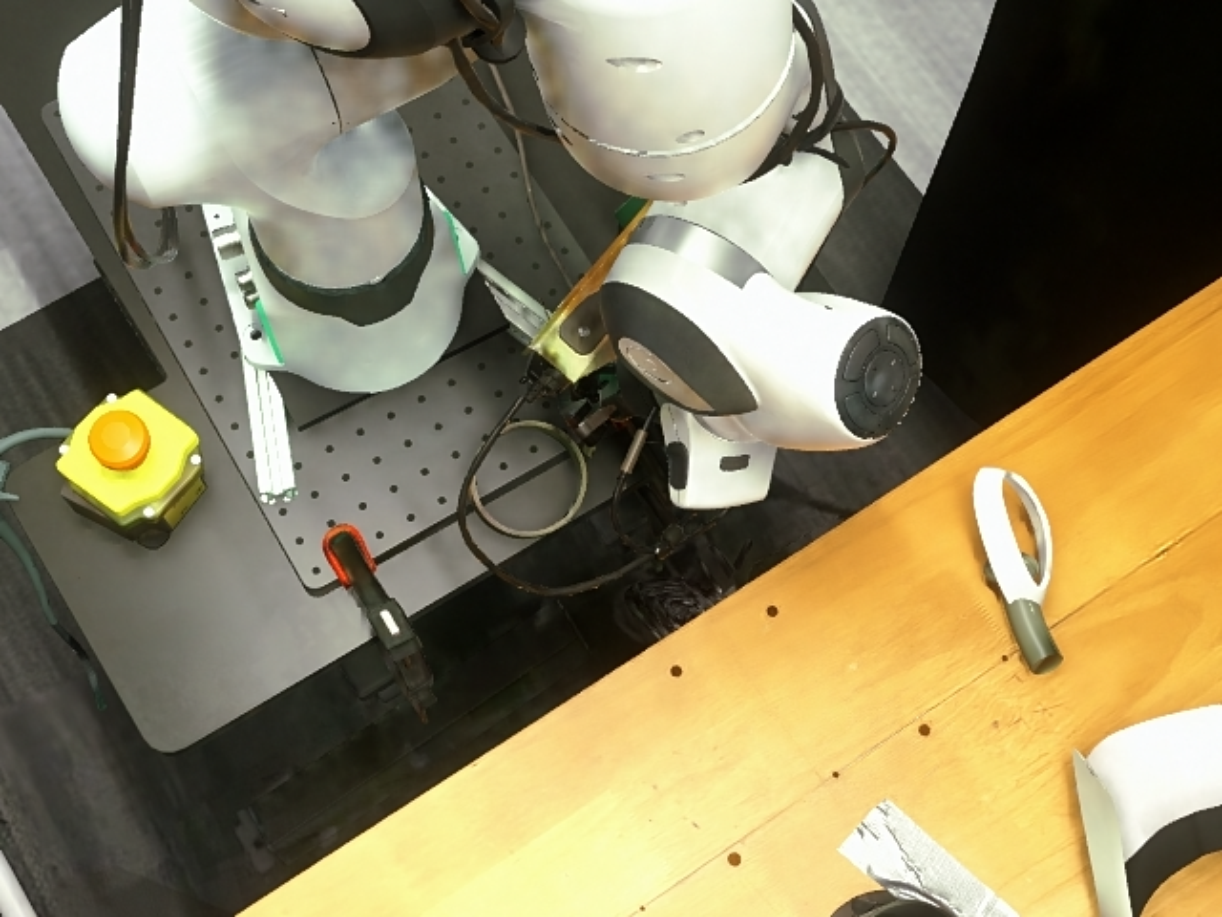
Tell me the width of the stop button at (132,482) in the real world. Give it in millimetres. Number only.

98

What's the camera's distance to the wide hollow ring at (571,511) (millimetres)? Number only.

1177

